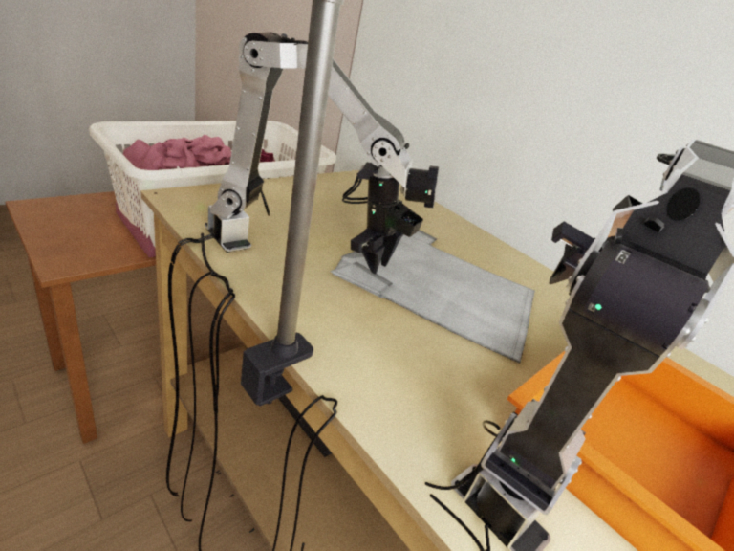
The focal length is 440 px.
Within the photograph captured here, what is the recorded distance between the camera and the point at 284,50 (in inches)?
27.02

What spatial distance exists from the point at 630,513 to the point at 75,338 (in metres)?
1.26

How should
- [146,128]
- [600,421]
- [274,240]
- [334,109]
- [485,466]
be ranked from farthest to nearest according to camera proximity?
[334,109]
[146,128]
[274,240]
[600,421]
[485,466]

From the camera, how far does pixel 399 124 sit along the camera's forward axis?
155.9 cm

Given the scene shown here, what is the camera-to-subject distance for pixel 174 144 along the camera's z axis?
1169 millimetres

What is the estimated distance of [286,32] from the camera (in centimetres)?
191.1

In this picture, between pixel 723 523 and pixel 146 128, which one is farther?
pixel 146 128

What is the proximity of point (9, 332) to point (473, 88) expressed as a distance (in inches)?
73.48

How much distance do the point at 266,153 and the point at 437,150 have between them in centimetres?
55.6

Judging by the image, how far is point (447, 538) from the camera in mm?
496

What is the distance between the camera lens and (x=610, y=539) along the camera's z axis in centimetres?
53.7

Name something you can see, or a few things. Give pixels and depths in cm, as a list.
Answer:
- side table (84,226): 122.8 cm

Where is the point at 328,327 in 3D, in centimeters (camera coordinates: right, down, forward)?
(-6.6, 8.9, 75.5)

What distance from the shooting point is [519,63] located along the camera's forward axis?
120.1cm

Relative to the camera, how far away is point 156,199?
1.00 m

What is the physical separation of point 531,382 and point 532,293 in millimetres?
407

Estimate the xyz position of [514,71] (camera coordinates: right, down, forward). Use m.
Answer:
(0.406, -0.561, 1.216)

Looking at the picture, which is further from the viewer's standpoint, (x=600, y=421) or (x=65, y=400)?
(x=65, y=400)
